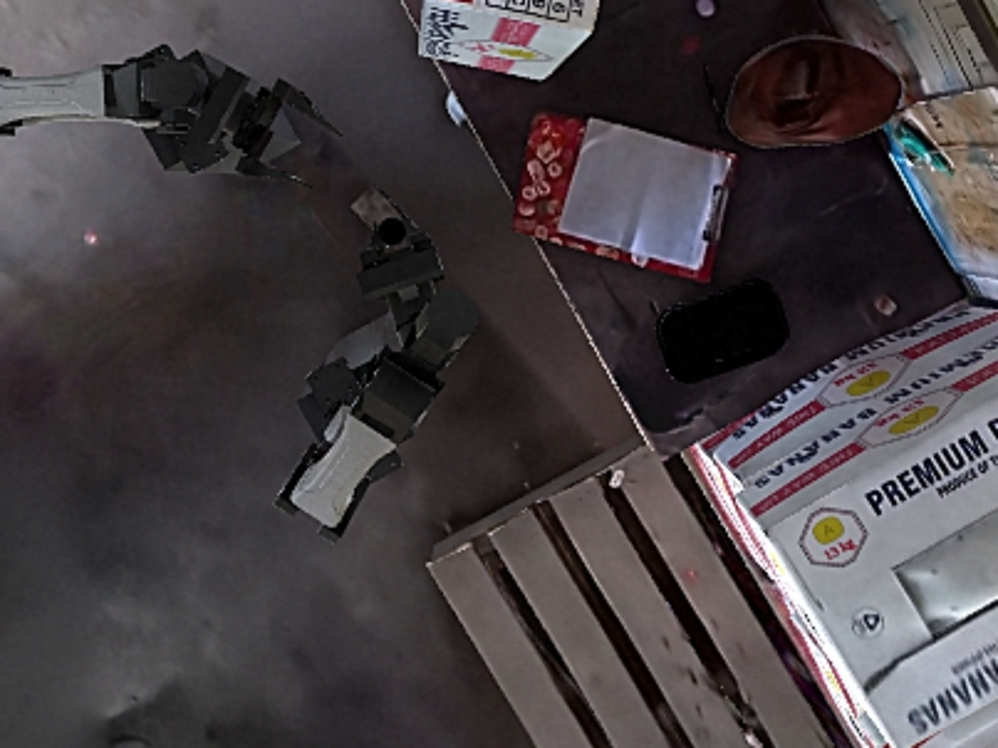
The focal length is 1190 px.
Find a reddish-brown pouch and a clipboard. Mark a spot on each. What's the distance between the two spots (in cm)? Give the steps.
Reddish-brown pouch: at (768, 90), depth ≈ 186.6 cm
Clipboard: at (617, 189), depth ≈ 200.4 cm
Offset in the image plane ≈ 26.0 cm
Depth offset = 200.4 - 186.6 = 13.8 cm
Distance = √(offset in the image plane² + depth offset²) = √(26.0² + 13.8²) = 29.4 cm
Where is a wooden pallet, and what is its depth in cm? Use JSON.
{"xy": [657, 687], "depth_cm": 253.7}
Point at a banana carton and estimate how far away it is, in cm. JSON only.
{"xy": [957, 533], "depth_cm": 155.5}
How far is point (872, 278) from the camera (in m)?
2.03
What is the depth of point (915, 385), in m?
1.76
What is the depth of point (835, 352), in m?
2.03
